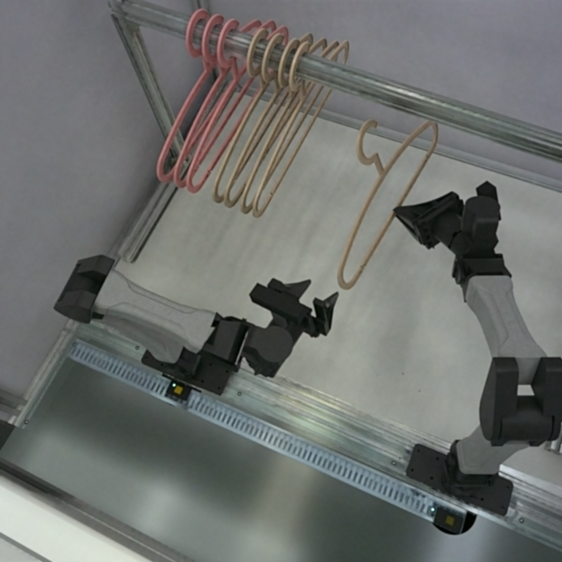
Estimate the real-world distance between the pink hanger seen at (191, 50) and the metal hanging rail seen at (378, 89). 13.4 inches
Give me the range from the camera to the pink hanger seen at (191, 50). 37.4 inches
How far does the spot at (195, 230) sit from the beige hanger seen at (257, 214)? 15.4 inches
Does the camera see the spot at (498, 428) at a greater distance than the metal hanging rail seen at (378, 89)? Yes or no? no
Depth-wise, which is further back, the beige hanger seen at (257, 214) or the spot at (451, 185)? the spot at (451, 185)
